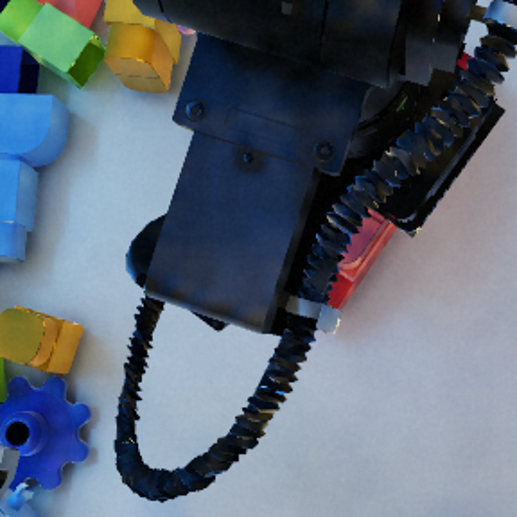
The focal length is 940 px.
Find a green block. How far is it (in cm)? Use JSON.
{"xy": [58, 36], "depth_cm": 57.4}
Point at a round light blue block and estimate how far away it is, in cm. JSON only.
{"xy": [11, 137], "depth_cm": 56.5}
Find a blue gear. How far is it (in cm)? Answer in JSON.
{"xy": [56, 435], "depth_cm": 55.3}
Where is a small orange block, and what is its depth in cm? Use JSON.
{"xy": [33, 329], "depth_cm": 51.9}
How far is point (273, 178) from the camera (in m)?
0.260
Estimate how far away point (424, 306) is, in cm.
56.7
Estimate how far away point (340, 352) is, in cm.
56.6
